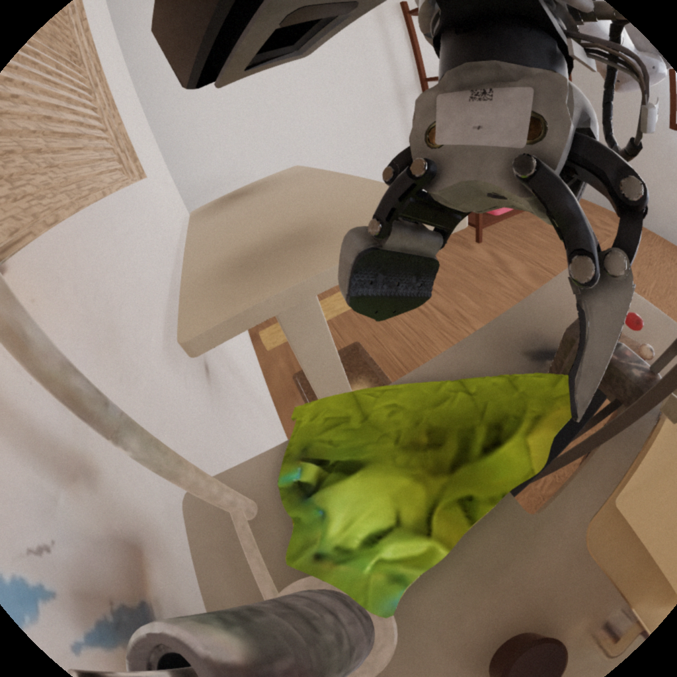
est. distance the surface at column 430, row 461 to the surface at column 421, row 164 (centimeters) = 16.4
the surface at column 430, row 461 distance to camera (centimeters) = 17.0
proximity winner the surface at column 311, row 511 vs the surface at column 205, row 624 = surface at column 205, row 624
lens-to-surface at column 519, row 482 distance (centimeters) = 12.6
